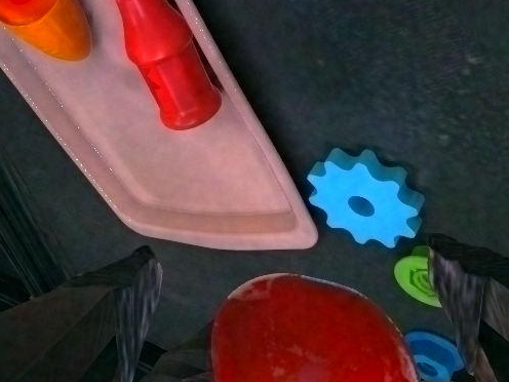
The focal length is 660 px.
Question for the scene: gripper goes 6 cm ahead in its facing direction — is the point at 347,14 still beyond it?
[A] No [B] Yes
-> B
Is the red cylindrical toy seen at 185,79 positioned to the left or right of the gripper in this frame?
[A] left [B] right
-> A
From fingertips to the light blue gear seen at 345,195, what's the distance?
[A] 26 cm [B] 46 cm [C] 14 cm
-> C
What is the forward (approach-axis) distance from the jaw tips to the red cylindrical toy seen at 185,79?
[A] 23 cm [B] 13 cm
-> B
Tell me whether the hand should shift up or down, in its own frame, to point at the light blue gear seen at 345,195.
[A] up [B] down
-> B
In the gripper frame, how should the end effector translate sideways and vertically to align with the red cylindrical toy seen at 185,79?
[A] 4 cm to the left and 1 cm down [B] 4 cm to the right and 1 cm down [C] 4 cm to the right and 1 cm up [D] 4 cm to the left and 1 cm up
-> A
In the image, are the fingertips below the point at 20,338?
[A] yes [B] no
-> B
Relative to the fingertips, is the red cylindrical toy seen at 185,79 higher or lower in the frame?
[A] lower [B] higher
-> B
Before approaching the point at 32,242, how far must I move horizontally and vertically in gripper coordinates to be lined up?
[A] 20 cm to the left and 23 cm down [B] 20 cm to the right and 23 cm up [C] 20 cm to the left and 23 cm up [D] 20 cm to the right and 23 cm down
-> A
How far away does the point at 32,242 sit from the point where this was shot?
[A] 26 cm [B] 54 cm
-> B
